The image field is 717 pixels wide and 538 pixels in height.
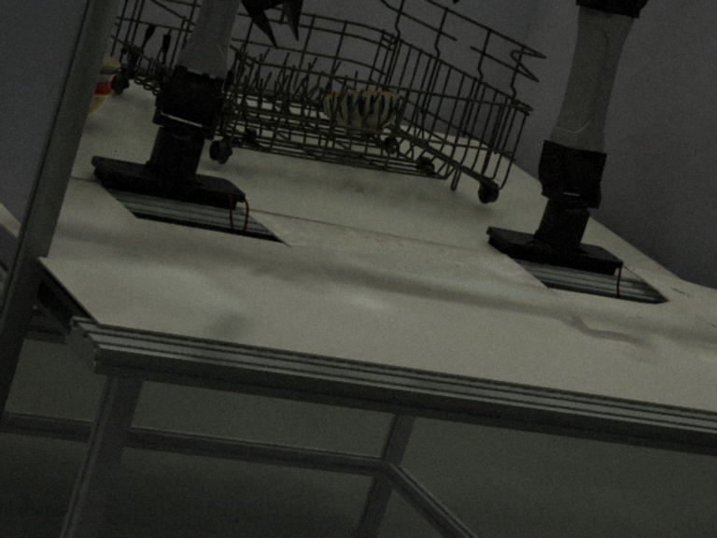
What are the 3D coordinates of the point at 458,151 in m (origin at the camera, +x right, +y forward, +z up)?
(0.163, 4.286, 0.190)

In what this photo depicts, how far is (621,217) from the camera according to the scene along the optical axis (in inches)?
162.25

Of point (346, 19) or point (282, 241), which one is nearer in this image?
point (282, 241)

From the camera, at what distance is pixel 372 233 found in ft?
11.61

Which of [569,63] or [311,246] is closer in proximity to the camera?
[311,246]

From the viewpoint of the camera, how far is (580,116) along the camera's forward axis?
3.68m

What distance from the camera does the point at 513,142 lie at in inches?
174.29

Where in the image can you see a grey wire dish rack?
(220, 155)

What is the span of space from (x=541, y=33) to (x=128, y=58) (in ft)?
2.54

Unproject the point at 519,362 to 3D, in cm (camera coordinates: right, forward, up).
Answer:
(19.1, 313.8, -11.1)

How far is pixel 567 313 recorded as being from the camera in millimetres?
3442

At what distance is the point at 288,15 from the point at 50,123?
3.016 ft

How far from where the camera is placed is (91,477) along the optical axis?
281.3 cm

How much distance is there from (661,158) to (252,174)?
28.10 inches

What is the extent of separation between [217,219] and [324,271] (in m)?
0.18

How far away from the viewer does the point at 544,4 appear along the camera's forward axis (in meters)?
4.41

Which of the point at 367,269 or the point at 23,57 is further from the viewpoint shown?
the point at 367,269

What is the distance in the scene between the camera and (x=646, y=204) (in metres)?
4.07
